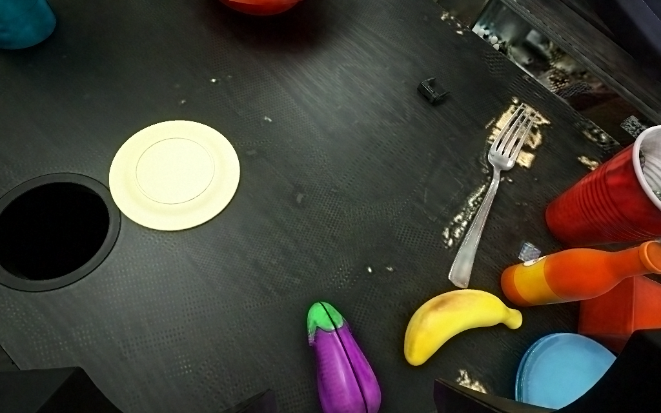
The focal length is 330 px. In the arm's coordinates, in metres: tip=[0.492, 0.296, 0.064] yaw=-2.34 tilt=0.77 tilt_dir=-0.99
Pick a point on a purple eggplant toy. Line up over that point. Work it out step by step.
Purple eggplant toy: at (326, 333)
Where the gripper would land: (330, 376)
Error right in the image ≈ 0.000 m
Error up in the image ≈ 0.023 m
Image right, in the arm's axes = (cos(yaw), sin(yaw)) = (cos(-2.34), sin(-2.34)) = (-0.696, -0.718)
Image up, in the arm's axes = (-sin(yaw), cos(yaw)) = (0.718, -0.696)
Move = error right × image right + error up × image up = 0.000 × (-0.696, -0.718) + 0.023 × (0.718, -0.696) = (0.017, -0.016) m
Goal = tip + move = (0.492, 0.296) + (0.017, -0.016) = (0.509, 0.280) m
Distance to move = √(0.017² + (-0.016)²) = 0.023 m
Already lined up (within 0.02 m)? 0.023 ≥ 0.02, so no
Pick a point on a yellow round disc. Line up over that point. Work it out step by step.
Yellow round disc: at (153, 185)
Where the gripper would land: (330, 376)
Error right in the image ≈ -0.122 m
Error up in the image ≈ 0.136 m
Image right, in the arm's axes = (cos(yaw), sin(yaw)) = (cos(-2.34), sin(-2.34)) = (-0.696, -0.718)
Image up, in the arm's axes = (-sin(yaw), cos(yaw)) = (0.718, -0.696)
Move = error right × image right + error up × image up = -0.122 × (-0.696, -0.718) + 0.136 × (0.718, -0.696) = (0.183, -0.007) m
Goal = tip + move = (0.492, 0.296) + (0.183, -0.007) = (0.675, 0.289) m
Distance to move = √(0.183² + (-0.007)²) = 0.183 m
Already lined up (within 0.02 m)? 0.183 ≥ 0.02, so no
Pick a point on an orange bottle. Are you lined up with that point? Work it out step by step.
Orange bottle: at (572, 273)
Where the gripper would land: (330, 376)
Error right in the image ≈ 0.151 m
Error up in the image ≈ 0.049 m
Image right, in the arm's axes = (cos(yaw), sin(yaw)) = (cos(-2.34), sin(-2.34)) = (-0.696, -0.718)
Image up, in the arm's axes = (-sin(yaw), cos(yaw)) = (0.718, -0.696)
Move = error right × image right + error up × image up = 0.151 × (-0.696, -0.718) + 0.049 × (0.718, -0.696) = (-0.070, -0.143) m
Goal = tip + move = (0.492, 0.296) + (-0.070, -0.143) = (0.422, 0.153) m
Distance to move = √((-0.070)² + (-0.143)²) = 0.159 m
Lined up (within 0.02 m)? 0.159 ≥ 0.02, so no
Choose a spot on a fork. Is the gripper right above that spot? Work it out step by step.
Fork: at (470, 247)
Where the gripper would land: (330, 376)
Error right in the image ≈ 0.131 m
Error up in the image ≈ 0.083 m
Image right, in the arm's axes = (cos(yaw), sin(yaw)) = (cos(-2.34), sin(-2.34)) = (-0.696, -0.718)
Image up, in the arm's axes = (-sin(yaw), cos(yaw)) = (0.718, -0.696)
Move = error right × image right + error up × image up = 0.131 × (-0.696, -0.718) + 0.083 × (0.718, -0.696) = (-0.032, -0.152) m
Goal = tip + move = (0.492, 0.296) + (-0.032, -0.152) = (0.460, 0.144) m
Distance to move = √((-0.032)² + (-0.152)²) = 0.155 m
Lined up (within 0.02 m)? 0.155 ≥ 0.02, so no
